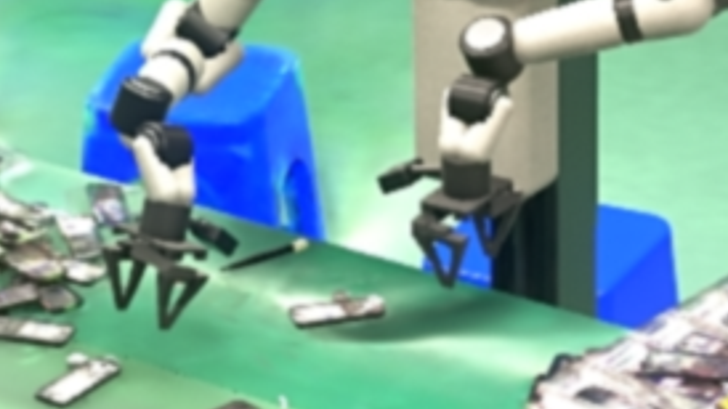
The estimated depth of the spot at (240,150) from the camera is 5.75 m.
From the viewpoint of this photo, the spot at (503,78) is 4.28 m away.
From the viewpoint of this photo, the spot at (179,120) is 5.75 m away.
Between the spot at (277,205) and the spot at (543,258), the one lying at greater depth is the spot at (277,205).
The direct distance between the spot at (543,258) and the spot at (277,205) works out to 1.11 m.
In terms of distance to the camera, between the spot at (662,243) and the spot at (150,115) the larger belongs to the spot at (662,243).
